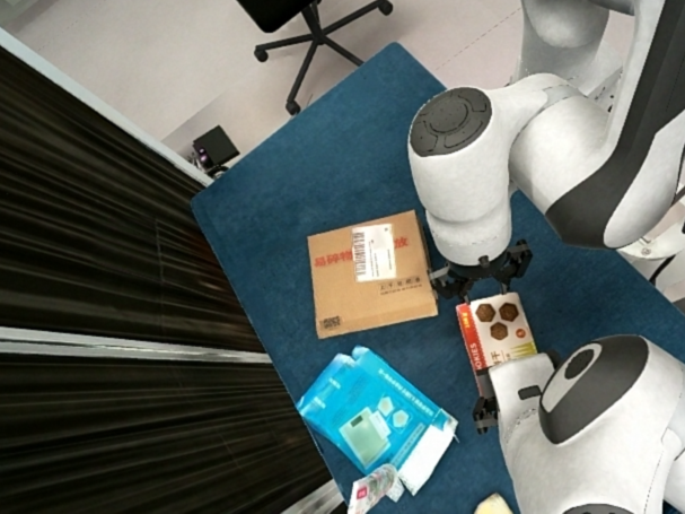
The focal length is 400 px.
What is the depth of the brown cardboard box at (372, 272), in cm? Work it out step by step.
Physical span ≈ 20.7 cm
Endpoints: (312, 285), (431, 261)
Apparent span = √((431 - 312)² + (285 - 261)²) = 121 px
Distance from the camera = focal length × physical span / apparent span = 400 × 20.7 / 121 = 68.4 cm
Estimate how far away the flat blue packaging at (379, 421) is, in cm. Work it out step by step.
Physical span ≈ 23.9 cm
Endpoints: (321, 373), (434, 467)
Apparent span = √((434 - 321)² + (467 - 373)²) = 147 px
Distance from the camera = focal length × physical span / apparent span = 400 × 23.9 / 147 = 65.0 cm
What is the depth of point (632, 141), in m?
0.265
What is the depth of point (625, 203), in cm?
29.3
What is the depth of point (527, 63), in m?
0.624
